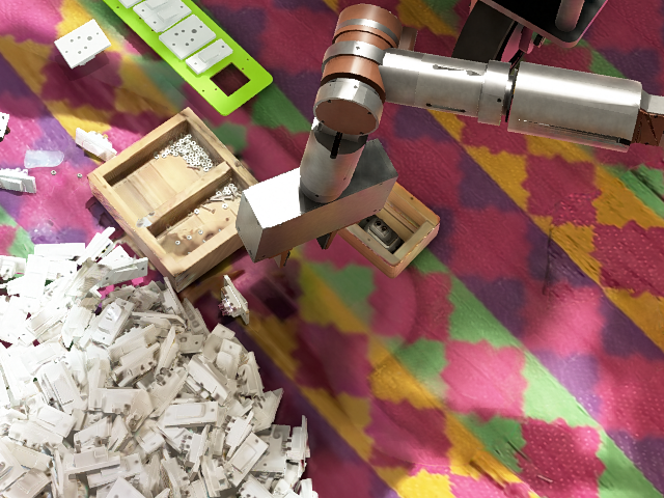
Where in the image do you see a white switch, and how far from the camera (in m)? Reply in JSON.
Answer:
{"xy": [234, 304], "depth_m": 1.294}

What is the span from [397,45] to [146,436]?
0.498 metres

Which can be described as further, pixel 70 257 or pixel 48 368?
pixel 70 257

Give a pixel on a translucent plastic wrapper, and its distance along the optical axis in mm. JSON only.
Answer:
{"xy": [32, 158], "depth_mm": 1397}

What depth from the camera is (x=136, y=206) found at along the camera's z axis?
136.5 centimetres

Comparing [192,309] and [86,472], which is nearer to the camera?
[86,472]

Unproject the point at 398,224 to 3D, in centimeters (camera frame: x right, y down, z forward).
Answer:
(7.7, -2.8, 136.7)

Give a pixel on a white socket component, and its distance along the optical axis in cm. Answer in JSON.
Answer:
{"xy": [85, 40], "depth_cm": 143.4}

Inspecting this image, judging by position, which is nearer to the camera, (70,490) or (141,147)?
(70,490)

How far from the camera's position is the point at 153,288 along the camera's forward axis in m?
1.307

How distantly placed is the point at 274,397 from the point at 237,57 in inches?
16.85

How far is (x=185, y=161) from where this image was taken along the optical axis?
4.570 feet

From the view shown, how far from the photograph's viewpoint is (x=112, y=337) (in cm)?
126.7

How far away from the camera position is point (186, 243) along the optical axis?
1346 mm

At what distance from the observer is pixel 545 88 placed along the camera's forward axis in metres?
0.950

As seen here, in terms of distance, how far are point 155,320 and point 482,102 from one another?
483 mm

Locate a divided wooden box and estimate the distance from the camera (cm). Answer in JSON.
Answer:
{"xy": [195, 175], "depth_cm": 138.5}

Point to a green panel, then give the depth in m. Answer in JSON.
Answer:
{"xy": [200, 58], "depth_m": 1.415}

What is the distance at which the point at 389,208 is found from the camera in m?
1.375

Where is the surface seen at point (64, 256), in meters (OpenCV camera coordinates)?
(-0.300, 0.009, 1.336)

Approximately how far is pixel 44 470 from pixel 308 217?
382 millimetres

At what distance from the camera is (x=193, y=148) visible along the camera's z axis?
4.579 ft
